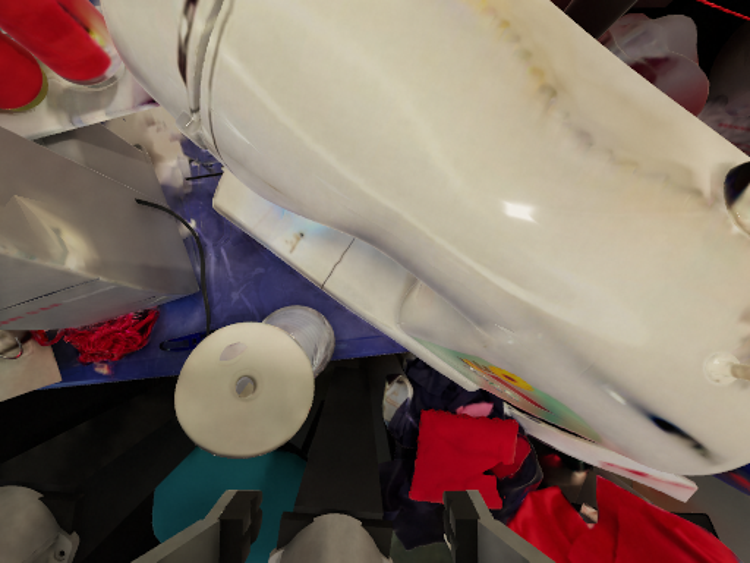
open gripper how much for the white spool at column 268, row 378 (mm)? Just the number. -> 114
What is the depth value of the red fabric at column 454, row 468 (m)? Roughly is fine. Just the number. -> 0.62
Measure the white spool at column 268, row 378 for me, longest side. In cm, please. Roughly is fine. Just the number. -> 20
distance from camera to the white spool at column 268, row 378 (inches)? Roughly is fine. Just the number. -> 9
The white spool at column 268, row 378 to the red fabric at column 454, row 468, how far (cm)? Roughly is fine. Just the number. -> 60
